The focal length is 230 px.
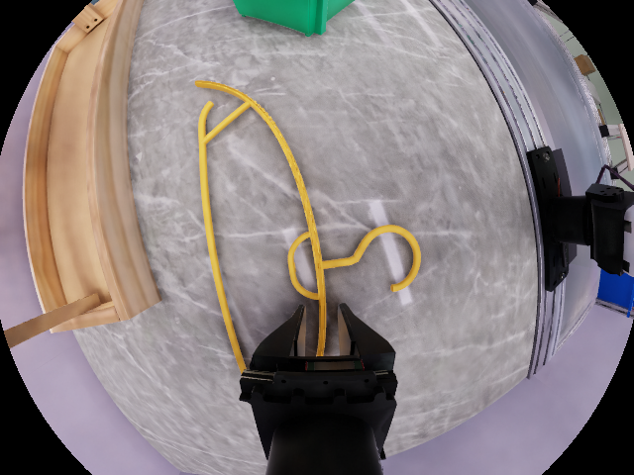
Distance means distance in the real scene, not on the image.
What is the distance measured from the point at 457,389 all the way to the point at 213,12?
1.916ft

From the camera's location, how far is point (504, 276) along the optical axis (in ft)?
0.65

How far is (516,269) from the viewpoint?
0.647 ft

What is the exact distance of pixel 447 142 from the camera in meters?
0.18

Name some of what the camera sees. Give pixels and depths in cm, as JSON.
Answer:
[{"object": "wooden rack", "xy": [94, 188], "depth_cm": 12.4}, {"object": "yellow hanger", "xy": [239, 357], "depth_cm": 18.6}]

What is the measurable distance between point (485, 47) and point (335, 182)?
33.2 centimetres

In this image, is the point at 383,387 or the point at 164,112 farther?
the point at 164,112

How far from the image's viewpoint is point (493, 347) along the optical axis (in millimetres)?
205

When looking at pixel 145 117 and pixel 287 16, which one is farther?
pixel 145 117

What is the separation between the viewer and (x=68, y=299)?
180 millimetres

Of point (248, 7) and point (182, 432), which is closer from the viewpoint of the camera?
point (248, 7)

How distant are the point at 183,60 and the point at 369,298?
1.064ft

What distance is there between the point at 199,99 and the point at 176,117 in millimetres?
30

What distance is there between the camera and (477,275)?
196 mm

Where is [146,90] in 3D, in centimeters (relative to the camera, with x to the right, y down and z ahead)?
(-20.0, -17.2, 16.9)

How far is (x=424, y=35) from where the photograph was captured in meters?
0.17

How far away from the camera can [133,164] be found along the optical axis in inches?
6.97

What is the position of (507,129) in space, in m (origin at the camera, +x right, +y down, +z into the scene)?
(0.233, -0.133, 0.183)
